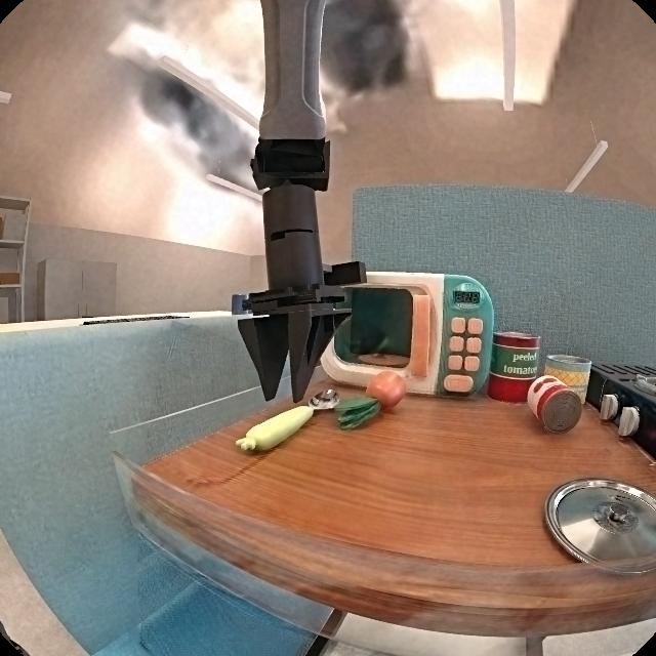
**Please compute the straight-line distance between the stove knob at (631, 415) and the point at (581, 239). (in centimeters) Roughly is fine. Answer in a sentence.**
The stove knob at (631, 415) and the point at (581, 239) sit about 30 centimetres from each other.

**how far away is the point at (522, 383) from the camera in this shot
(in centimeters) Roughly is fine. Answer in a sentence.**
Measured from the camera, the point at (522, 383) is 32 centimetres away.

**Give me the range from the camera to the stove knob at (631, 415). (in centimeters) Roughly is fine. Answer in a sentence.**
The camera depth at the stove knob at (631, 415) is 18 centimetres.

**How far into the scene is the point at (409, 398), counting from the camera? (in centimeters) Roughly is fine. Answer in a sentence.**
The depth of the point at (409, 398) is 36 centimetres.

